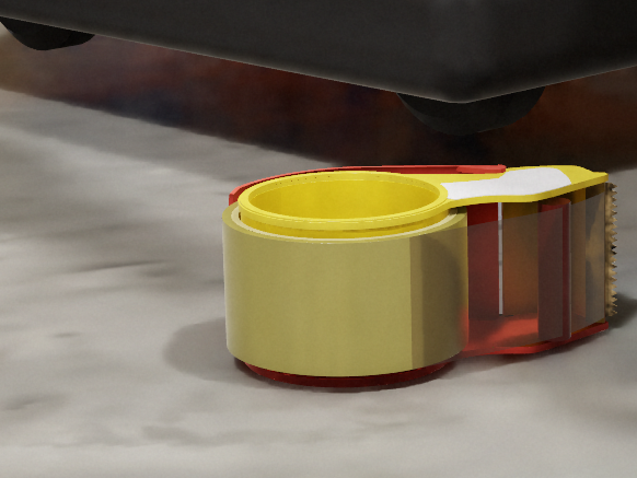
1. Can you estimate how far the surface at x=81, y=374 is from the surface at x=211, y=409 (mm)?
66 mm.
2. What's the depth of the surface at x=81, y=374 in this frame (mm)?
946 mm.
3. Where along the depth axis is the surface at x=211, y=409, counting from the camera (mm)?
903 mm.
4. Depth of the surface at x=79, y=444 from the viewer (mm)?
872 mm.
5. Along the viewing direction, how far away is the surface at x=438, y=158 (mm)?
1265 mm.
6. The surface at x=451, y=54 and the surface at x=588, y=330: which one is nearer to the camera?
The surface at x=588, y=330.
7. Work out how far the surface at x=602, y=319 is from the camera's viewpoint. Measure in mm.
978 mm.
